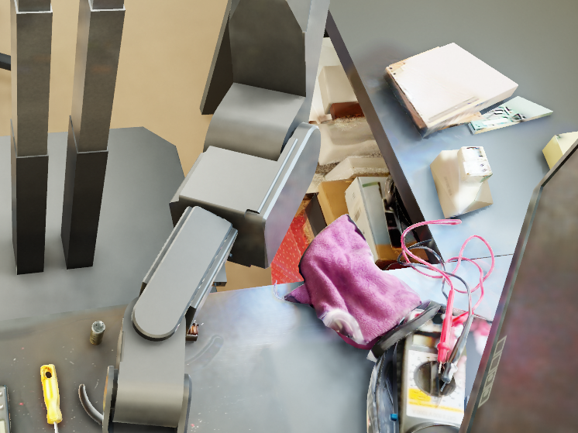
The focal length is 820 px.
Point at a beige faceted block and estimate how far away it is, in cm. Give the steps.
Position in the image: (456, 195)
Endpoints: (453, 150), (473, 210)
Size in pixels = sqrt((473 - 453)^2 + (210 - 150)^2) = 63 px
True size: about 9.0 cm
Depth = focal length * true size / size in pixels = 820 * 9.0 / 63 = 117.1 cm
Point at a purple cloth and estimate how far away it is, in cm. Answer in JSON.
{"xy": [345, 306], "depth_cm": 93.9}
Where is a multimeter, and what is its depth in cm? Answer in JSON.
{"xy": [443, 370], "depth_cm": 90.1}
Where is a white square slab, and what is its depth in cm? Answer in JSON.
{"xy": [430, 91], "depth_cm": 120.1}
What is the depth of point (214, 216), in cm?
79.7
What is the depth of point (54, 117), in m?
2.086
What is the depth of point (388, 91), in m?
1.233
